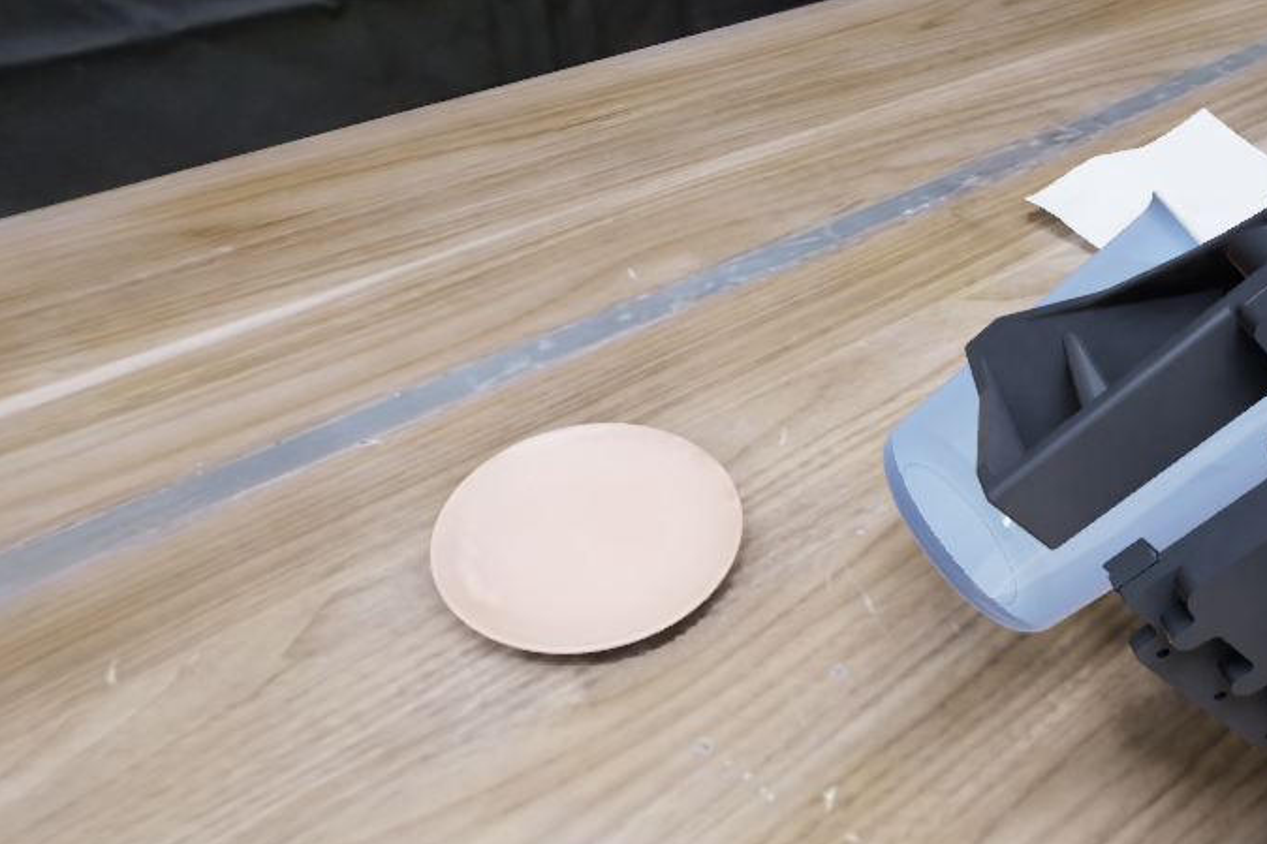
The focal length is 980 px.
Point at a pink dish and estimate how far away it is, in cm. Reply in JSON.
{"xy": [561, 585], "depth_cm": 30.9}
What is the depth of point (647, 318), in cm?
42.4
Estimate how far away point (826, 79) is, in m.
0.617
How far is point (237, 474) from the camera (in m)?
0.353
